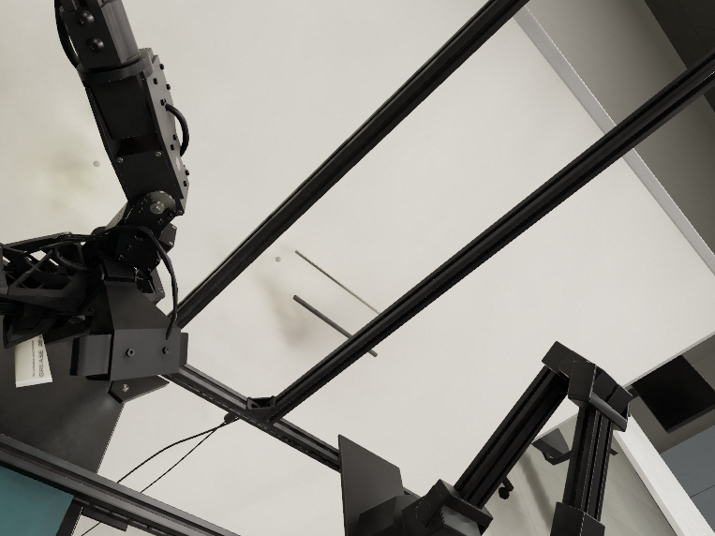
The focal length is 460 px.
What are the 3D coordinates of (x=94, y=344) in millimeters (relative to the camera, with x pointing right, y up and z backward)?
(-176, -47, -310)

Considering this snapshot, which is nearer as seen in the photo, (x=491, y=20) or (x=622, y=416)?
(x=491, y=20)

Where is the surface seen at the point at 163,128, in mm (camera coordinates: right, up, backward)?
(-137, 100, -307)

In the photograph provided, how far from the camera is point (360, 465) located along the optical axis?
75.4 centimetres

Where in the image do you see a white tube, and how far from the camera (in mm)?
[28,370], 415 mm

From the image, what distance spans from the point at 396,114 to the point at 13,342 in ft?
1.298

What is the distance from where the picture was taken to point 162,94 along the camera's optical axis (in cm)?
31.8

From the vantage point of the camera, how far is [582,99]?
65.3 centimetres

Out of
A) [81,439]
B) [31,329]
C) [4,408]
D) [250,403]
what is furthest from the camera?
[250,403]

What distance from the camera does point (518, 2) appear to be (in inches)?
14.68

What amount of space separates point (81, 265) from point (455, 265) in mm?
373

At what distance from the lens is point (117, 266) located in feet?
1.209

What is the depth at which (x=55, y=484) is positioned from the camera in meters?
0.428

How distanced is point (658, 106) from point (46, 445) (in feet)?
2.195

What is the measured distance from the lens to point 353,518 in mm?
676

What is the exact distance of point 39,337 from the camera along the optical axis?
16.95 inches

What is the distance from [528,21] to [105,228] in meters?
0.564

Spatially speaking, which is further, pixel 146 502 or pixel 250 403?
pixel 250 403
